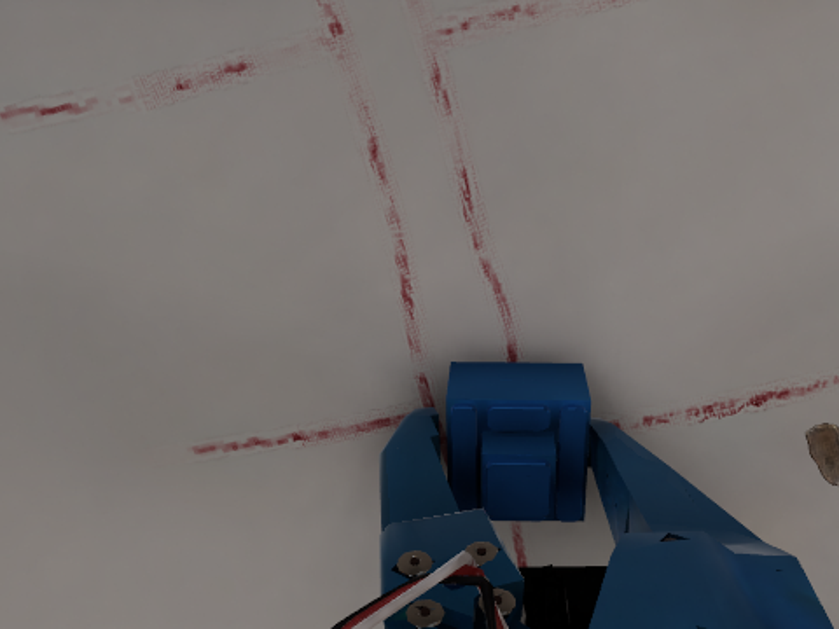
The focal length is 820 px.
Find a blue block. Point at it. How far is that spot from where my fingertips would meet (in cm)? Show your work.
Where the fingertips would meet: at (513, 421), depth ≈ 20.0 cm
Blue block: at (507, 411), depth ≈ 17.9 cm
Forward = object depth - fingertip depth = 17.9 - 20.0 = -2.1 cm
Right of the fingertips ≈ -0.2 cm
Down from the fingertips ≈ -0.5 cm
Total distance = √(forward² + right² + down²) = √((-2.1)² + (-0.2)² + (-0.5)²) = 2.2 cm
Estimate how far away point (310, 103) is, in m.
0.18
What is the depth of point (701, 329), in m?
0.19
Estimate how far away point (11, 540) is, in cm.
22.1
